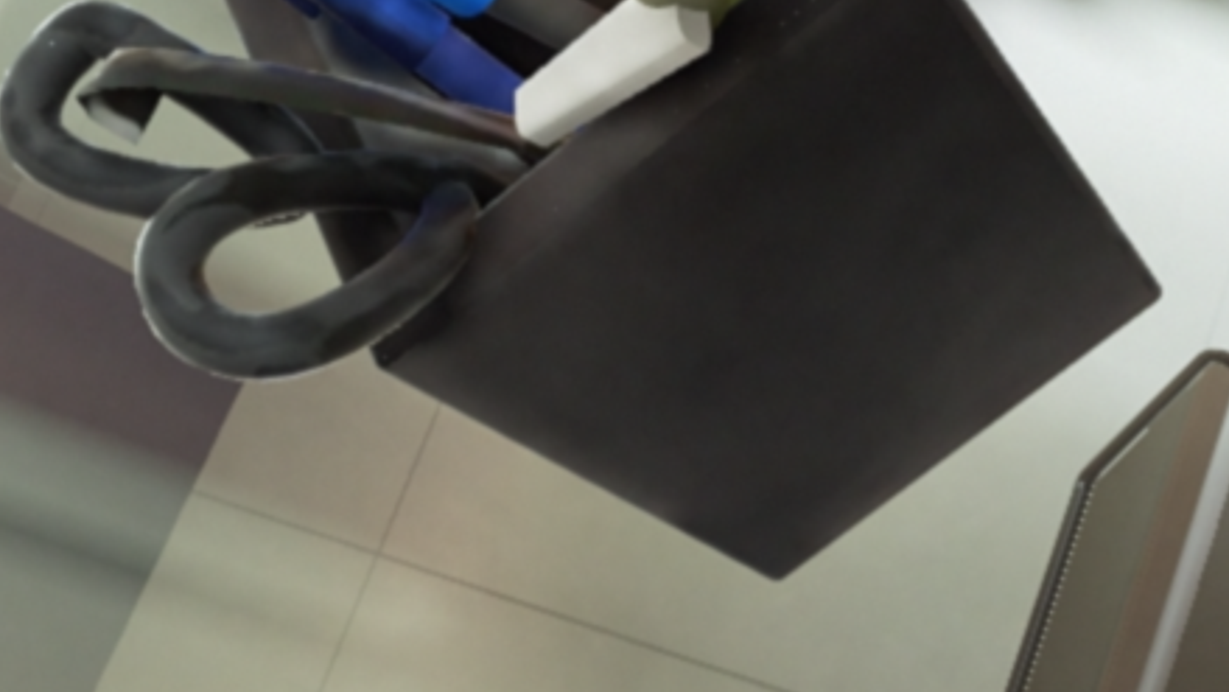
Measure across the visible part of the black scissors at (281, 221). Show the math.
True span ≈ 5.2 cm
Endpoints: (0, 142), (458, 271)
Apparent span = √((458 − 0)² + (271 − 142)²) = 476 px
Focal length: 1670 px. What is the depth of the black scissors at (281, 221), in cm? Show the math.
Depth = focal length × true span ÷ apparent span = 1670 × 5.2 ÷ 476 = 18.2 cm
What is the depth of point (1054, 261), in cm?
24.0
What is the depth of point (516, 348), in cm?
20.1
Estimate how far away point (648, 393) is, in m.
0.22
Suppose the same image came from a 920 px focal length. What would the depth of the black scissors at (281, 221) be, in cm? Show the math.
Depth = focal length × true span ÷ apparent span = 920 × 5.2 ÷ 476 = 10.1 cm
